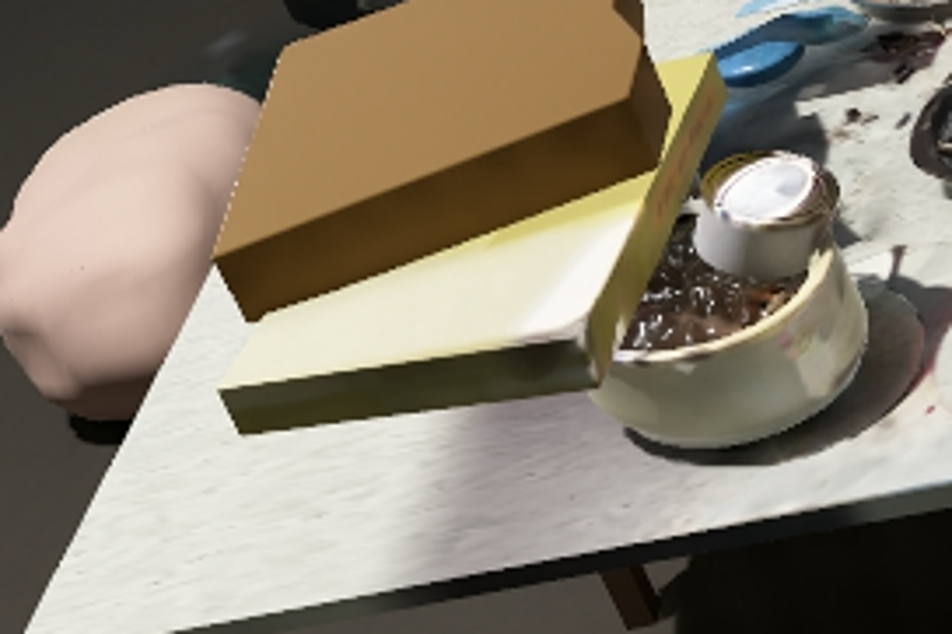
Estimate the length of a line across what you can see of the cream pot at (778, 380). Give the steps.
Physical size ≈ 17.9 cm
Opposite edges: (634, 429), (860, 299)
Size in the image = √((860 − 634)² + (429 − 299)²) = 261 px
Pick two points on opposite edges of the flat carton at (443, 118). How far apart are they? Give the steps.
Physical size ≈ 32.4 cm
Opposite edges: (231, 199), (643, 42)
Size in the image = √((643 − 231)² + (199 − 42)²) = 441 px
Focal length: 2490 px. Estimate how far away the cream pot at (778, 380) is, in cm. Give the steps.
Distance from the camera = focal length × physical size ÷ size in the image = 2490 × 17.9 ÷ 261 = 170.8 cm
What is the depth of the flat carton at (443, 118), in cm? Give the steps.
Distance from the camera = focal length × physical size ÷ size in the image = 2490 × 32.4 ÷ 441 = 182.9 cm
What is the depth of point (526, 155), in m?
1.742
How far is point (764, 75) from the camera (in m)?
2.101
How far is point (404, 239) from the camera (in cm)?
176.9
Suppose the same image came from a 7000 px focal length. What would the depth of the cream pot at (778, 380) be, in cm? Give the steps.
Distance from the camera = focal length × physical size ÷ size in the image = 7000 × 17.9 ÷ 261 = 480.1 cm
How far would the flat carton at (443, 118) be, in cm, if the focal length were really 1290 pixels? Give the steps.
Distance from the camera = focal length × physical size ÷ size in the image = 1290 × 32.4 ÷ 441 = 94.8 cm
